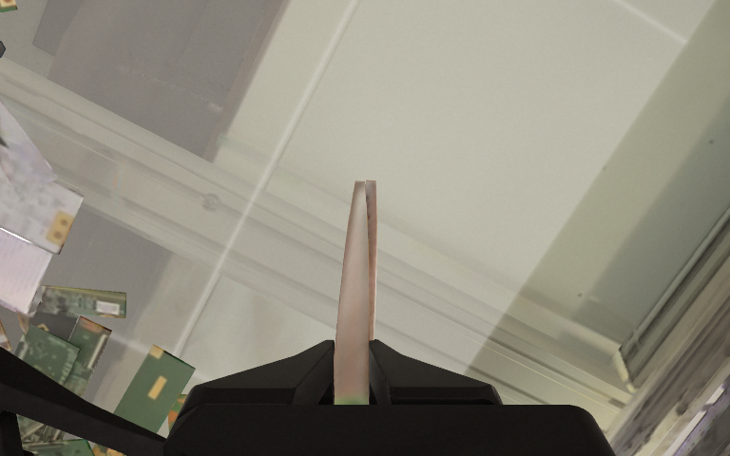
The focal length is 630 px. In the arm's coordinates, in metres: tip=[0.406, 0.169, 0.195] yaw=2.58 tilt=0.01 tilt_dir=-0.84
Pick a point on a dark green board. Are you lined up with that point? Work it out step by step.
Dark green board: at (162, 393)
Spot straight below the gripper: (361, 176)
Offset right in the image ≈ -0.148 m
Offset up in the image ≈ -0.163 m
Image right, in the arm's axes = (cos(yaw), sin(yaw)) = (cos(2.58), sin(2.58)) = (-0.846, 0.533)
Image up, in the arm's axes = (-sin(yaw), cos(yaw)) = (-0.533, -0.846)
Move = offset right · image right + offset up · image up = -0.148 · (-0.846, 0.533) + (-0.163) · (-0.533, -0.846) = (0.212, 0.059) m
Target = tip + move = (0.406, 0.169) + (0.212, 0.059) = (0.618, 0.228) m
Length of the move = √(0.212² + 0.059²) = 0.220 m
Lined up (within 0.02 m)? 0.220 ≥ 0.02, so no
